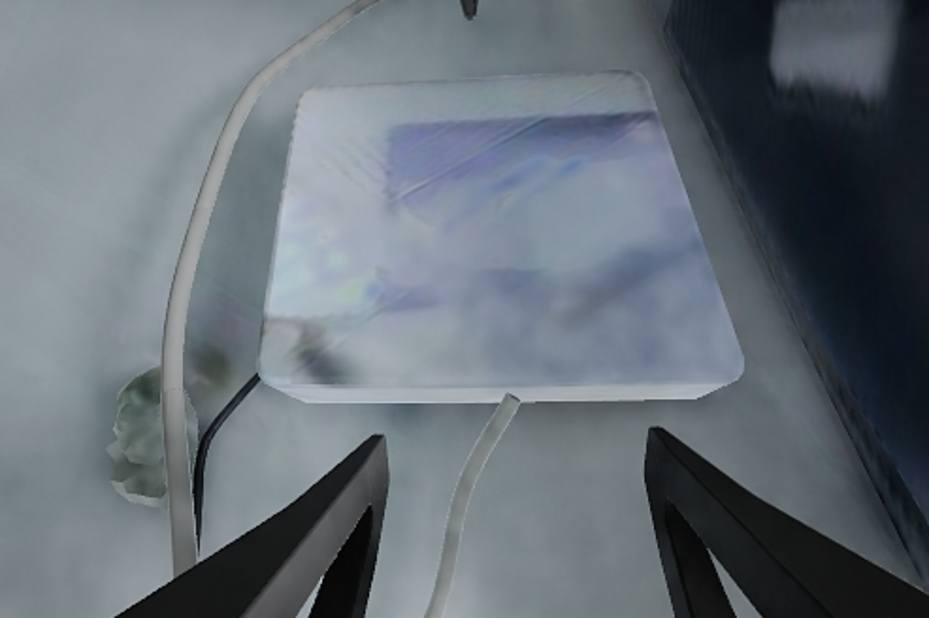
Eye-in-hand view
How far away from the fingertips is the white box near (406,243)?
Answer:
Approximately 76mm.
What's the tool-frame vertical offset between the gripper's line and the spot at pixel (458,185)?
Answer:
44mm up.
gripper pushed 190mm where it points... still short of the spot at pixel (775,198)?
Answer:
no
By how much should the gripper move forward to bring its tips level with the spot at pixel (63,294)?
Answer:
Around 83mm to go.
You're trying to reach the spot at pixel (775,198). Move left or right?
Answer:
Right!
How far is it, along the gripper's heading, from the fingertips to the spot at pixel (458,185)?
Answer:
About 77mm.
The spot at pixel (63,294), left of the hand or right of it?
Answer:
Left!
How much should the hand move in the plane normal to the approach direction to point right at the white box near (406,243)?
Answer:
Go 34mm left and 28mm up.
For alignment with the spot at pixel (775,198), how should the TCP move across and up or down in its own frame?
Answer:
It's 92mm right and 38mm up.
